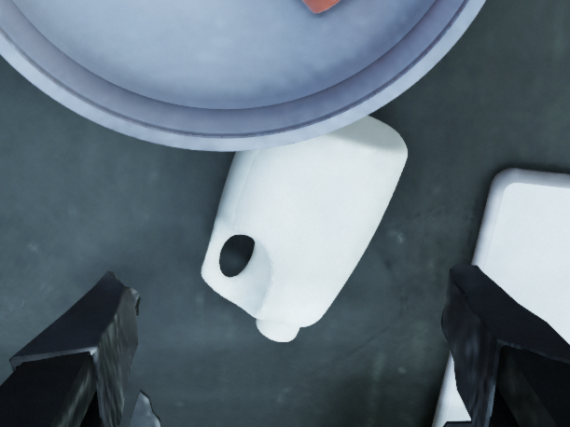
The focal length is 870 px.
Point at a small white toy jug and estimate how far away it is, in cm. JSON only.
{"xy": [354, 168], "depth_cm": 22.0}
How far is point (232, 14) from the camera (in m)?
0.22
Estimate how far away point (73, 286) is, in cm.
26.2
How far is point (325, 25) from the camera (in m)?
0.22
